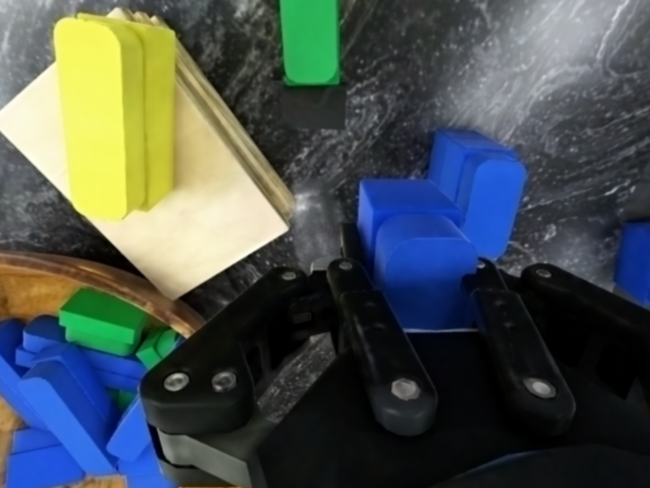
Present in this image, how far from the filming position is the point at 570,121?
28.6 centimetres

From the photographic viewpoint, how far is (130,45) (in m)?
0.17

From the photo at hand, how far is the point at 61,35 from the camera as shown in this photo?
16.0 cm

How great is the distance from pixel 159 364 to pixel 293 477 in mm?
40

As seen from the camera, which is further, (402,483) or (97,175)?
(97,175)

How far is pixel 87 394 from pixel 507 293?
1.236ft

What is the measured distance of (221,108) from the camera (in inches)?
10.77

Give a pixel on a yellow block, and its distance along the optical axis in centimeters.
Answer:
(108, 66), 16.5 centimeters

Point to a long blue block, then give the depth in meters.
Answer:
[71,380], 0.334 meters

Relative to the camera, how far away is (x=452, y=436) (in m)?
0.07

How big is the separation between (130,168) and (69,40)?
0.06 meters

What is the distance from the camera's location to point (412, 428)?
0.228 feet

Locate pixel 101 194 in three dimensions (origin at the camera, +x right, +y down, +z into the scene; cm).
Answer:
(-11.2, -2.5, 19.2)

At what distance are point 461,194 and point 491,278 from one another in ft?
0.41

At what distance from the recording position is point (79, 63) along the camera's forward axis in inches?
6.49

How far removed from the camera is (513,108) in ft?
0.93

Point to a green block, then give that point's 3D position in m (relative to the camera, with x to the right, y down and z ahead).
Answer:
(309,39), at (-0.008, -0.106, 0.195)

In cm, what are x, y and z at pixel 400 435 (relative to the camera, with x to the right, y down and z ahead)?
(1.4, 3.5, 7.1)

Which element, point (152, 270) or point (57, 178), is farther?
point (152, 270)
